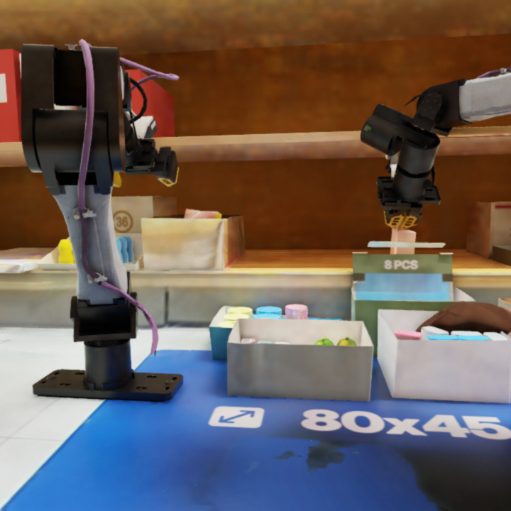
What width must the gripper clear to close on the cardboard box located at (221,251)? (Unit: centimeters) around 10.4 cm
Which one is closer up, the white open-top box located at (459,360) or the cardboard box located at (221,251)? the white open-top box
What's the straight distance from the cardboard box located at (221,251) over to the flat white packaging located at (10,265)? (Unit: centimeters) around 42.5 cm
